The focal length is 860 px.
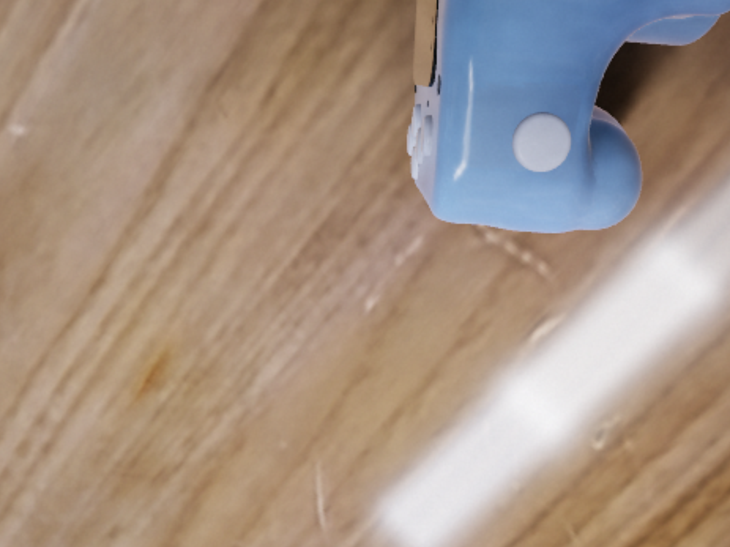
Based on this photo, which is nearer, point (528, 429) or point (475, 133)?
point (475, 133)

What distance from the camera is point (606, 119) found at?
4.80 inches

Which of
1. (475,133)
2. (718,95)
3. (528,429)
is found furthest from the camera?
(528,429)

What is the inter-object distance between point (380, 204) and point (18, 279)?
89 mm

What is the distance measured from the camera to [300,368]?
185mm

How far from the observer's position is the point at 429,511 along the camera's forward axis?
185 mm

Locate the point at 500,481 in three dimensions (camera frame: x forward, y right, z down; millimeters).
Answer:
(179, 28, 43)

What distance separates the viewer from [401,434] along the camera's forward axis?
183 millimetres

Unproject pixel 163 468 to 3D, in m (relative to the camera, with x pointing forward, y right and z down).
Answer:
(0.201, -0.047, 0.045)

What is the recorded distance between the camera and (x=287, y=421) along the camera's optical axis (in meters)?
0.189

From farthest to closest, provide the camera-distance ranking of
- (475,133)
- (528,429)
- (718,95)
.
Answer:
(528,429), (718,95), (475,133)

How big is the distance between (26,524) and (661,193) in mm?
169

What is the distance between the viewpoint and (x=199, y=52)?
0.175 meters

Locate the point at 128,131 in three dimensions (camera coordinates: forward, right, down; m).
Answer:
(0.183, -0.050, -0.030)

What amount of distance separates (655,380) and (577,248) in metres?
0.030

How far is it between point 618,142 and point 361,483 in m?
0.102

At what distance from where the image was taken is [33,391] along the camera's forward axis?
0.675 ft

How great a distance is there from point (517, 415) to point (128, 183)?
3.78 inches

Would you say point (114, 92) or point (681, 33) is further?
point (114, 92)

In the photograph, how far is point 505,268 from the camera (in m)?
0.168

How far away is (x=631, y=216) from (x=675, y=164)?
12 millimetres

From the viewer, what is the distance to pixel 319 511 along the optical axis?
192 millimetres
